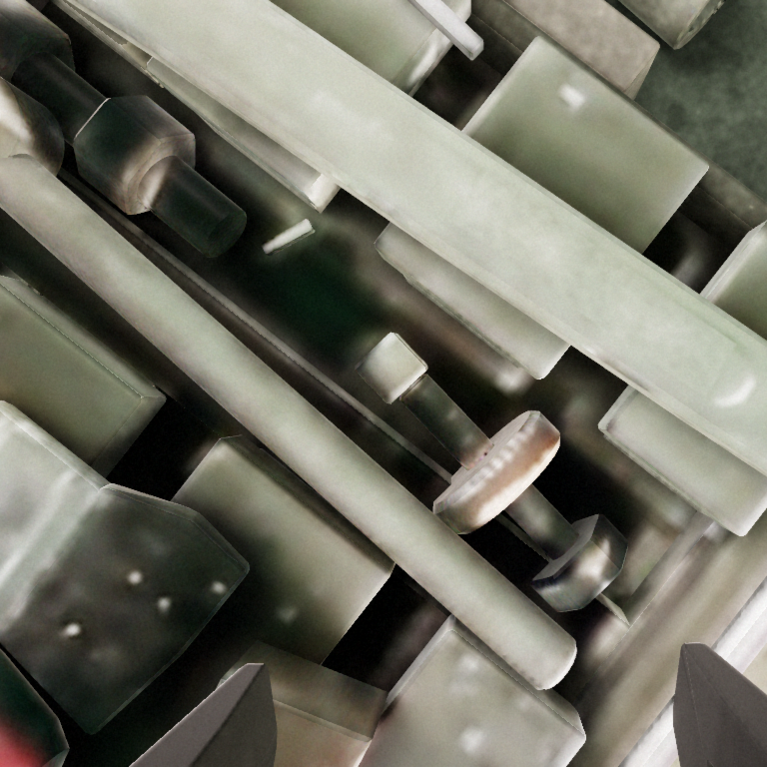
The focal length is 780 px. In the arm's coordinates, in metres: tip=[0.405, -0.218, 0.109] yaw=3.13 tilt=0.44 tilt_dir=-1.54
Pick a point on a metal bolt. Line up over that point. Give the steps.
Metal bolt: at (569, 548)
Going straight down, the gripper lands at: (478, 591)
Offset right in the picture ≈ 0.020 m
Offset up in the picture ≈ 0.006 m
Picture right, in the arm's axes = (cos(yaw), sin(yaw)) = (cos(3.13), sin(3.13)) = (-1.000, 0.012)
Picture up, in the arm's axes = (-sin(yaw), cos(yaw)) = (-0.012, -1.000)
Move = offset right * picture right + offset up * picture up = 0.020 * (-1.000, 0.012) + 0.006 * (-0.012, -1.000) = (-0.020, -0.006) m
Target = tip + move = (0.405, -0.218) + (-0.020, -0.006) = (0.385, -0.224) m
Length of the move = sqrt((-0.020)^2 + (-0.006)^2) = 0.021 m
Lined up already (within 0.02 m)? 0.021 >= 0.02, so no
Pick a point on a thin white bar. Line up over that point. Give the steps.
Thin white bar: at (430, 9)
Going straight down, the gripper lands at: (478, 591)
Offset right in the picture ≈ -0.009 m
Offset up in the picture ≈ 0.119 m
Picture right, in the arm's axes = (cos(yaw), sin(yaw)) = (cos(3.13), sin(3.13)) = (-1.000, 0.012)
Picture up, in the arm's axes = (-sin(yaw), cos(yaw)) = (-0.012, -1.000)
Move = offset right * picture right + offset up * picture up = -0.009 * (-1.000, 0.012) + 0.119 * (-0.012, -1.000) = (0.008, -0.119) m
Target = tip + move = (0.405, -0.218) + (0.008, -0.119) = (0.413, -0.337) m
Length of the move = sqrt(0.008^2 + (-0.119)^2) = 0.119 m
Lined up already (within 0.02 m)? 0.119 >= 0.02, so no
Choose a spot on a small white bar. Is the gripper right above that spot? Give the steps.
Small white bar: at (269, 249)
Going straight down, the gripper lands at: (478, 591)
Offset right in the picture ≈ -0.052 m
Offset up in the picture ≈ 0.076 m
Picture right, in the arm's axes = (cos(yaw), sin(yaw)) = (cos(3.13), sin(3.13)) = (-1.000, 0.012)
Picture up, in the arm's axes = (-sin(yaw), cos(yaw)) = (-0.012, -1.000)
Move = offset right * picture right + offset up * picture up = -0.052 * (-1.000, 0.012) + 0.076 * (-0.012, -1.000) = (0.051, -0.077) m
Target = tip + move = (0.405, -0.218) + (0.051, -0.077) = (0.456, -0.295) m
Length of the move = sqrt(0.051^2 + (-0.077)^2) = 0.092 m
Lined up (within 0.02 m)? 0.092 >= 0.02, so no
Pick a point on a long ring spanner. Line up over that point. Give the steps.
Long ring spanner: at (5, 121)
Going straight down, the gripper lands at: (478, 591)
Offset right in the picture ≈ -0.096 m
Offset up in the picture ≈ 0.096 m
Picture right, in the arm's axes = (cos(yaw), sin(yaw)) = (cos(3.13), sin(3.13)) = (-1.000, 0.012)
Picture up, in the arm's axes = (-sin(yaw), cos(yaw)) = (-0.012, -1.000)
Move = offset right * picture right + offset up * picture up = -0.096 * (-1.000, 0.012) + 0.096 * (-0.012, -1.000) = (0.095, -0.097) m
Target = tip + move = (0.405, -0.218) + (0.095, -0.097) = (0.500, -0.315) m
Length of the move = sqrt(0.095^2 + (-0.097)^2) = 0.136 m
Lined up already (within 0.02 m)? 0.136 >= 0.02, so no
